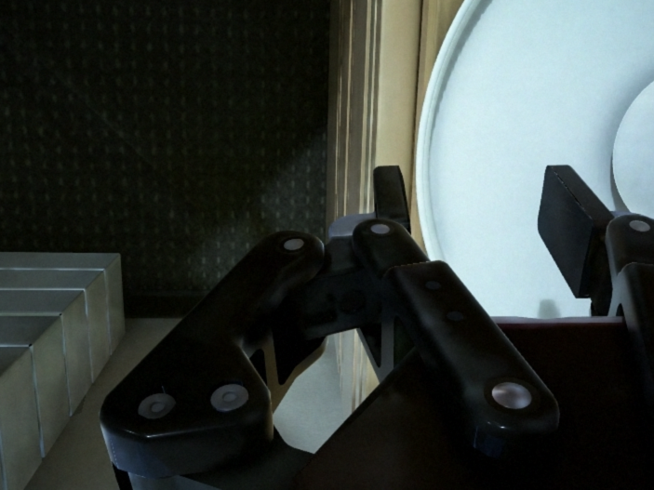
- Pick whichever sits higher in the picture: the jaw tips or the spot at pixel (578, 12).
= the spot at pixel (578, 12)
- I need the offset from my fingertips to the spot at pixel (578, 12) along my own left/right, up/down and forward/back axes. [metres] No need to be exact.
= right: 0.06 / up: 0.04 / forward: 0.11
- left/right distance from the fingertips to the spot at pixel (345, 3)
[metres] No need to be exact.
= left: 0.04
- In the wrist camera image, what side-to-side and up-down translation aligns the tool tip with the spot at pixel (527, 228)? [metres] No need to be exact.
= right: 0.05 / down: 0.06
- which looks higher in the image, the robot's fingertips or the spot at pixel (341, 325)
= the robot's fingertips
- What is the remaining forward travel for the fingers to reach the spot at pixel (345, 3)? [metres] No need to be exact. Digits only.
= 0.42
